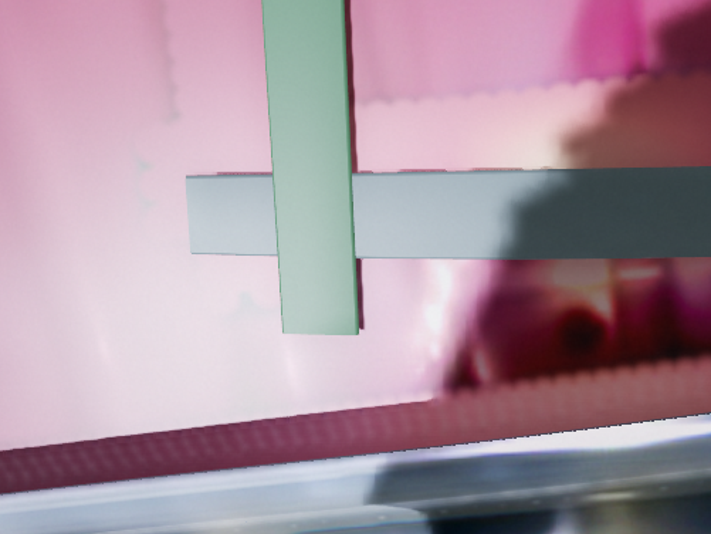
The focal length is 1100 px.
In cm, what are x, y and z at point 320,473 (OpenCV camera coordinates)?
(-0.7, 4.0, 21.1)

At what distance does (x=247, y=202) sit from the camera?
22.0 cm

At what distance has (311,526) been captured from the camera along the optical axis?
23.3cm

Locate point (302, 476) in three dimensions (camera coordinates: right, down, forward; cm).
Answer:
(-1.0, 4.1, 21.2)

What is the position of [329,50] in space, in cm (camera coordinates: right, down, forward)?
(-0.4, -4.0, 20.9)

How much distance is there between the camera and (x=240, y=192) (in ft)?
0.721

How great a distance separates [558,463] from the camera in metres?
0.200

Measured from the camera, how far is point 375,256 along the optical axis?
0.711ft

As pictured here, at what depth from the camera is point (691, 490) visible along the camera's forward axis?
213mm

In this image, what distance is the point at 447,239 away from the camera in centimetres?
21.3

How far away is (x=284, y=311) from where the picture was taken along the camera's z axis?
22.2 cm

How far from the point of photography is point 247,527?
0.772 feet
